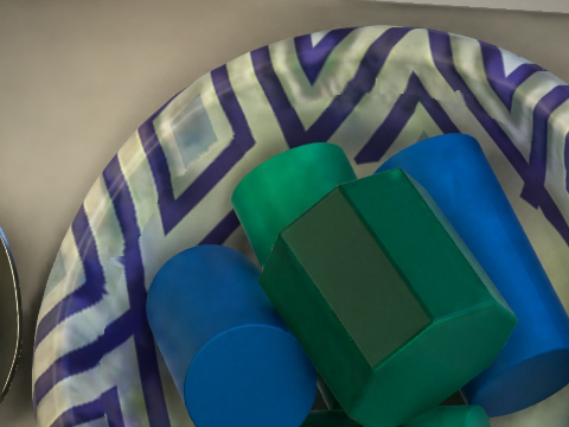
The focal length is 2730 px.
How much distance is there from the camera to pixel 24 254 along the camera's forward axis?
685mm

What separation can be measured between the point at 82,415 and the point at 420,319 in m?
0.097

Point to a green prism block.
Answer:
(397, 276)

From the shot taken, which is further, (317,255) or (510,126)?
(510,126)

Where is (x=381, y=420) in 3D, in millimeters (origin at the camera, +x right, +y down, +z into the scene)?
(21, 45, 591)

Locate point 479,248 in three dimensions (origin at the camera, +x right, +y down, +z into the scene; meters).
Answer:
(0.043, 0.008, 0.609)

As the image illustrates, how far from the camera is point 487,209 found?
616mm

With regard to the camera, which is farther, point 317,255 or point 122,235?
point 122,235

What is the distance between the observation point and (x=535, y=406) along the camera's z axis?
62.6 cm

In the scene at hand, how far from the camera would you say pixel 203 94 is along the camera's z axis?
643mm

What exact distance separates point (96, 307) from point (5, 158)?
7.4 cm

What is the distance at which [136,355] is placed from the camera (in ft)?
2.122

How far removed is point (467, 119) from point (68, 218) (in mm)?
111

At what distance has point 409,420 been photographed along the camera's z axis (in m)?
0.599

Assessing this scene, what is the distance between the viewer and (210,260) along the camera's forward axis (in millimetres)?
632

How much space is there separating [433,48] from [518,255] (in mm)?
54

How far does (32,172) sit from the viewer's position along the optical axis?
694 mm

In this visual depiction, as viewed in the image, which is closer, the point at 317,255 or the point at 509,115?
the point at 317,255
